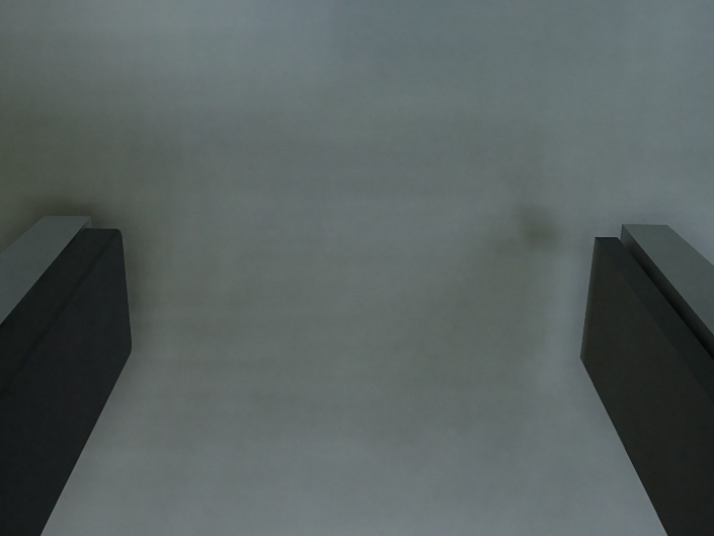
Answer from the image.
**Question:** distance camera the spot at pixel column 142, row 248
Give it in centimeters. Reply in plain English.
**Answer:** The camera is 10.0 cm from the spot at pixel column 142, row 248.

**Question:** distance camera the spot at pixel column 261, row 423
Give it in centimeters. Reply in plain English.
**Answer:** The camera is 10.8 cm from the spot at pixel column 261, row 423.

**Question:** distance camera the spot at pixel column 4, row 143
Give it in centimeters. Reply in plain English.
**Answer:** The camera is 9.5 cm from the spot at pixel column 4, row 143.

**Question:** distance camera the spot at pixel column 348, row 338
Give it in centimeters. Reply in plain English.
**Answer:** The camera is 10.4 cm from the spot at pixel column 348, row 338.

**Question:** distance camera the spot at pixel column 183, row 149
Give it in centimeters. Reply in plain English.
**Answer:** The camera is 9.5 cm from the spot at pixel column 183, row 149.

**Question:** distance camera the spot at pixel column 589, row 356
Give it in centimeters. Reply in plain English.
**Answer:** The camera is 8.1 cm from the spot at pixel column 589, row 356.

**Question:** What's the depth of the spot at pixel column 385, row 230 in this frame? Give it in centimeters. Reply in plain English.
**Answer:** It's 9.9 cm away.

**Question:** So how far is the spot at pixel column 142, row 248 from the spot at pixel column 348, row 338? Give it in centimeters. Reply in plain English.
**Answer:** I'd say 2.5 cm.

